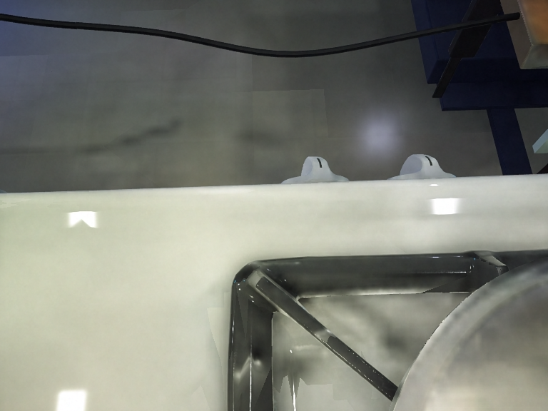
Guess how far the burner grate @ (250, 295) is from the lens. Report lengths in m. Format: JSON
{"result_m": 0.23}
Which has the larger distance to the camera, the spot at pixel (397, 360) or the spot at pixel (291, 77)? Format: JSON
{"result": "spot at pixel (291, 77)"}
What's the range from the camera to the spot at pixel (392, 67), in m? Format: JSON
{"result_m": 1.44}
